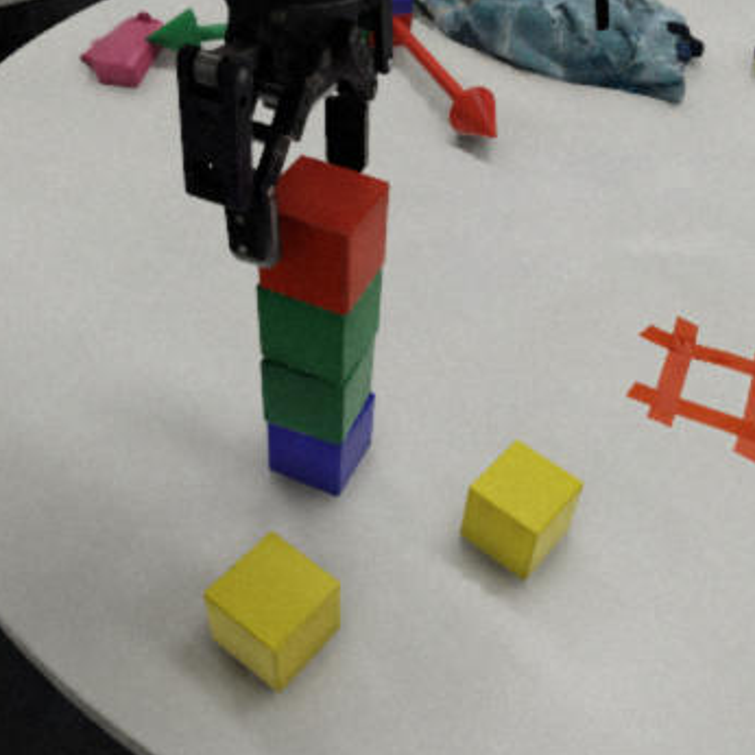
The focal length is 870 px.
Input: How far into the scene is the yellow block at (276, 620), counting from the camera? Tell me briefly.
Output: Somewhere near 17 inches.
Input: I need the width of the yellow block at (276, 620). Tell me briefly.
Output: Looks like 3 inches.
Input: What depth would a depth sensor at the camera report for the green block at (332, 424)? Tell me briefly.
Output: Depth: 19 inches.
